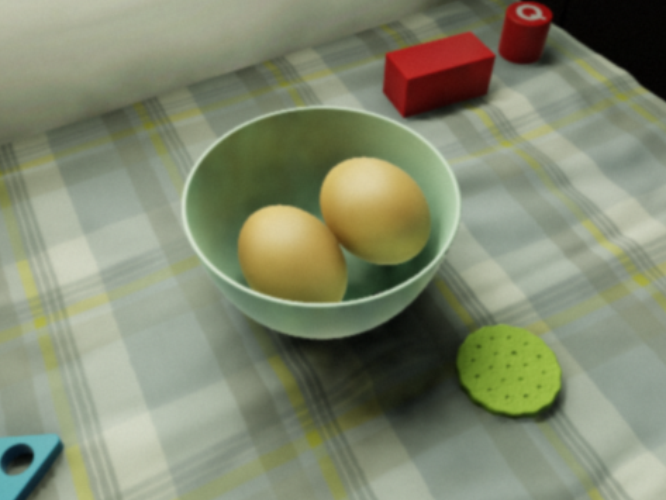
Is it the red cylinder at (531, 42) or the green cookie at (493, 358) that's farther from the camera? The red cylinder
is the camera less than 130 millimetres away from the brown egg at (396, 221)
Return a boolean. False
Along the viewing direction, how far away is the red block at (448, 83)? About 403 millimetres
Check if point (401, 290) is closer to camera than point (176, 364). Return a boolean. True
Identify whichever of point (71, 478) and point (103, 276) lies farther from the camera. Point (103, 276)
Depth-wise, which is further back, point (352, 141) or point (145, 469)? Point (352, 141)
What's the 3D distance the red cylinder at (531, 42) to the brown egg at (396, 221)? About 215 millimetres
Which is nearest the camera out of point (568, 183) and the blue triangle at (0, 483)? The blue triangle at (0, 483)
